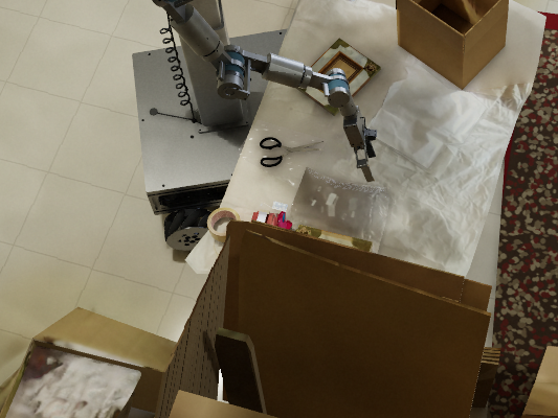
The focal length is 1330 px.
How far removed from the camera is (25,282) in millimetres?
4616

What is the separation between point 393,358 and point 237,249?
21.78 inches

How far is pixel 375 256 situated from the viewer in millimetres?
3701

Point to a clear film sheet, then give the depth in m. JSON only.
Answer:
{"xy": [289, 164], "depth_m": 4.146}

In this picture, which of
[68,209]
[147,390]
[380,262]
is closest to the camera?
[380,262]

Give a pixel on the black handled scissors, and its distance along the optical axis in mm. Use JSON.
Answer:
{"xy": [280, 143], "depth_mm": 4169}

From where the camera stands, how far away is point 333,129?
4.190 metres

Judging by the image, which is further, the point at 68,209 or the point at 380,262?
the point at 68,209

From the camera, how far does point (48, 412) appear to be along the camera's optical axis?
13.117ft

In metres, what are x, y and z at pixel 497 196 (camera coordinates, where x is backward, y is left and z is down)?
(-4.616, -0.758, -0.042)

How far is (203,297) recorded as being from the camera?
3586 millimetres

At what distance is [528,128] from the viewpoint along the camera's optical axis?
15.476 feet

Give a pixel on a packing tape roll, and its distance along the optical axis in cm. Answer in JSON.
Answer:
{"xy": [213, 218], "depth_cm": 404.8}

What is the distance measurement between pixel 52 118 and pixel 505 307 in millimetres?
1782

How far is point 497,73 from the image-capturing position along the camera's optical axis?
13.882 ft

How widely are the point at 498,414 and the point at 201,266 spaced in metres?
1.081

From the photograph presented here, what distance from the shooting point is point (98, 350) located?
13.340 feet

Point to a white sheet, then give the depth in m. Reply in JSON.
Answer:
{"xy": [419, 110], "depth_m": 4.192}

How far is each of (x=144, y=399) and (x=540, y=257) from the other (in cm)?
140.5

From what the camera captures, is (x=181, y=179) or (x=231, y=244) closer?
(x=231, y=244)

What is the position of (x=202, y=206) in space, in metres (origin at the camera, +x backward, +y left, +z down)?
(-4.524, 0.260, -0.009)
